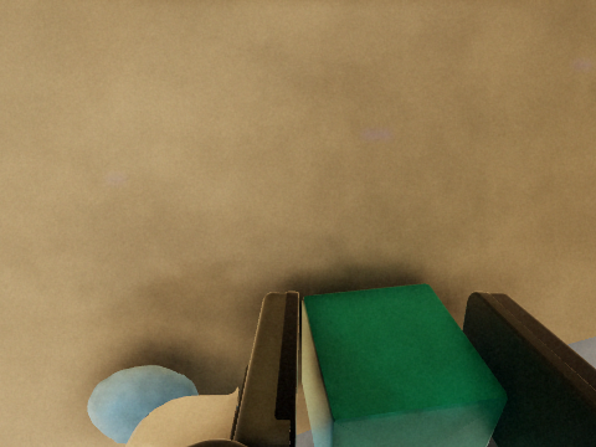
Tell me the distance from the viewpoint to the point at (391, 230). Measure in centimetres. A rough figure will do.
8 cm.

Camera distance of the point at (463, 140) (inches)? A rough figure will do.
3 in.

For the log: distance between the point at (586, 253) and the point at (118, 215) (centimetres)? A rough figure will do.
10 cm.

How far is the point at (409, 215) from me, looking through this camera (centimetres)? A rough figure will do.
8 cm.

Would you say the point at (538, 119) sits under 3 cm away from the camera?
No.

